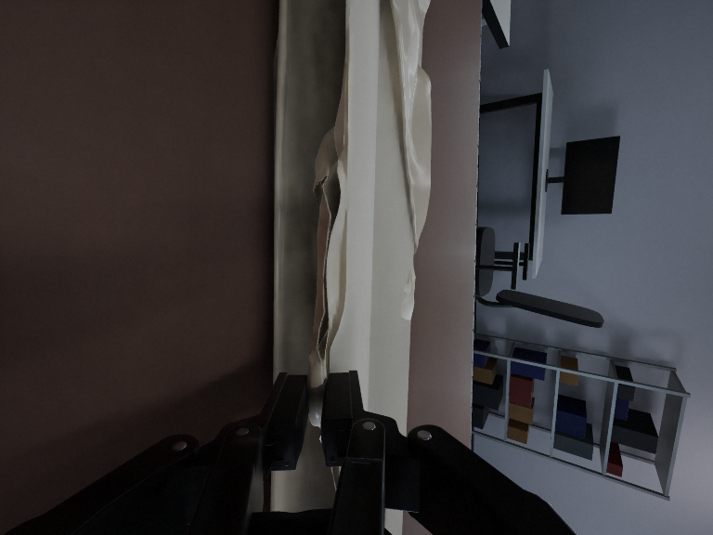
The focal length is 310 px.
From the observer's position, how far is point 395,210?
12.49 inches

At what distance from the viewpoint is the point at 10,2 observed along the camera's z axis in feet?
0.34

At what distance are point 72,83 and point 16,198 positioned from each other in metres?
0.05

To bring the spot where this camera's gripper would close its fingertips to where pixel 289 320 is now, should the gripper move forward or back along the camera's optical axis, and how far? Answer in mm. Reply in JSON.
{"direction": "forward", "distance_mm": 35}

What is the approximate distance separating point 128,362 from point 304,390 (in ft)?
0.26

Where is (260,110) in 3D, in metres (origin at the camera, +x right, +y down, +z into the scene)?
(-0.058, -0.094, 0.189)

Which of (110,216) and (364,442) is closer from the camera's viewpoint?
(364,442)

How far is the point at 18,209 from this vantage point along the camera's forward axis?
10.8 cm

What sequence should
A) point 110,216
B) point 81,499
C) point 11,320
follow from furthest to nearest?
point 110,216 > point 11,320 > point 81,499

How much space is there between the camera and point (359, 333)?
0.743 feet

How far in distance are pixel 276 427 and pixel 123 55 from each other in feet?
0.53

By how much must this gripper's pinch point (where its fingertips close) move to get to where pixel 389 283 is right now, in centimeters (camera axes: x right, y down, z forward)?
(5.3, -4.9, 15.0)

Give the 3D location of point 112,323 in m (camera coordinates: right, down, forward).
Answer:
(-0.103, 0.024, 0.133)

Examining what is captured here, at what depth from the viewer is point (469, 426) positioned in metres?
0.74

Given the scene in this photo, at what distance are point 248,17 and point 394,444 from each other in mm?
225

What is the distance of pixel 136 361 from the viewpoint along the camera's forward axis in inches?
5.58

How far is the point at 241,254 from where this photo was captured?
7.27 inches

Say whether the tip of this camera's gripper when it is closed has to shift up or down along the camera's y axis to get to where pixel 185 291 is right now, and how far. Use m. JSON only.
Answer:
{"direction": "up", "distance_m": 0.053}

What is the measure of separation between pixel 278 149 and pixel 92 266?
11.1cm

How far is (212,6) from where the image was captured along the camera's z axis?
0.524ft

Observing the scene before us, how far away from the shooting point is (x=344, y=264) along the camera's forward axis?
18.4 centimetres

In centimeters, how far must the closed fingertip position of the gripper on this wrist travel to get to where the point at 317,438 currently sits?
8.7

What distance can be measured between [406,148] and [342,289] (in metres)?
0.19

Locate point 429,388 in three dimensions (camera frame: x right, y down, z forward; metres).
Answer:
(0.112, 0.186, 0.482)

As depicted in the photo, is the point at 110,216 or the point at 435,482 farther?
the point at 110,216

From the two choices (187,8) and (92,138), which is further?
(187,8)

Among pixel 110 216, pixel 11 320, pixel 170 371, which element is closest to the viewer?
pixel 11 320
